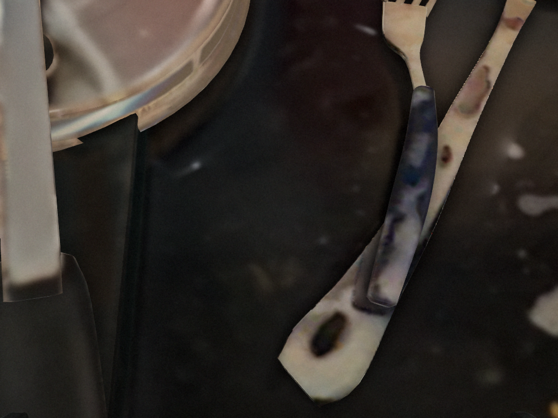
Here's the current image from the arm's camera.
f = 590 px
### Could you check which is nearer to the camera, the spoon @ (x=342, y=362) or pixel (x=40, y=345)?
pixel (x=40, y=345)

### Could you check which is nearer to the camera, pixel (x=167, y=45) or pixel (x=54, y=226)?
pixel (x=54, y=226)

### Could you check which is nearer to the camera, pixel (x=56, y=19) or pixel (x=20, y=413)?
pixel (x=20, y=413)

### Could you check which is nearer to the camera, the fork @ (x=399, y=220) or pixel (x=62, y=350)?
pixel (x=62, y=350)

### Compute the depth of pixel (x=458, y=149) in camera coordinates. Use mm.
252 mm

